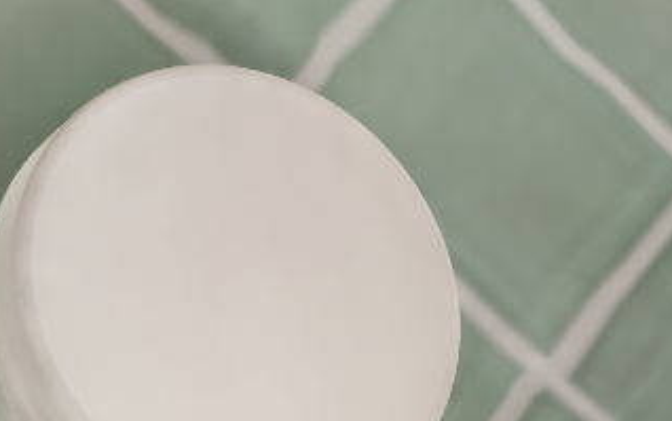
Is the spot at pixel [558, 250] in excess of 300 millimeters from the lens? yes
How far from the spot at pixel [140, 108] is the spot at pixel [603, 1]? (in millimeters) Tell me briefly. Best guess: 109 millimeters.
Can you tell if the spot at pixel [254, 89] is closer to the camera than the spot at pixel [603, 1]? yes
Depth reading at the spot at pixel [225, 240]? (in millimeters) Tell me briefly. 504 millimeters.
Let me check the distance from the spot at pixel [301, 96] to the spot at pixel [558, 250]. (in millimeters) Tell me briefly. Around 75 millimeters.
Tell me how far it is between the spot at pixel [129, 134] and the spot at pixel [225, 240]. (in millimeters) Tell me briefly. approx 16 millimeters
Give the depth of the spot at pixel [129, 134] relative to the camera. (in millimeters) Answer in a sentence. It's 504 millimeters away.
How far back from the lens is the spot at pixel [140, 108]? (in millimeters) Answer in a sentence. The spot at pixel [140, 108] sits about 505 millimeters away.
